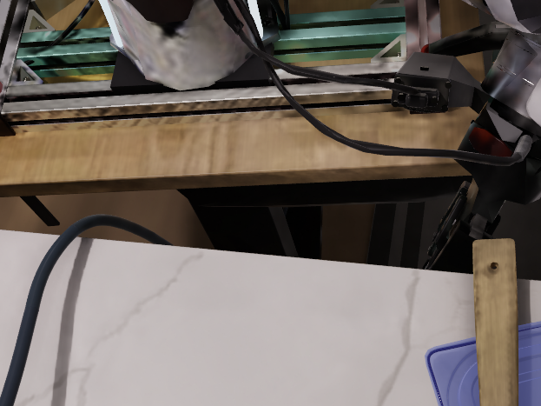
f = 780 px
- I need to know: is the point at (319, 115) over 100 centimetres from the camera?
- no
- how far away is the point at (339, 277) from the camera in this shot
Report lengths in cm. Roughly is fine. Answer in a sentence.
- The estimated depth of the point at (339, 277) from the camera is 51 centimetres.
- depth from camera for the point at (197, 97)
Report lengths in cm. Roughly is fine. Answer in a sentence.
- In this image, the depth of the point at (197, 97) is roughly 83 centimetres.
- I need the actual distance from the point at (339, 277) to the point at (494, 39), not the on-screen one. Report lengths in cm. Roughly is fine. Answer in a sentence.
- distance from the point at (339, 277) to the point at (494, 39) is roughly 35 centimetres
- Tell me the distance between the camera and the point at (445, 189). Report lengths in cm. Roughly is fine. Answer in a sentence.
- The depth of the point at (445, 189) is 84 centimetres.
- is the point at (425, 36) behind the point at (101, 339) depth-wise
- yes
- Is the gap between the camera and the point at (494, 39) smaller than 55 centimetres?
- no
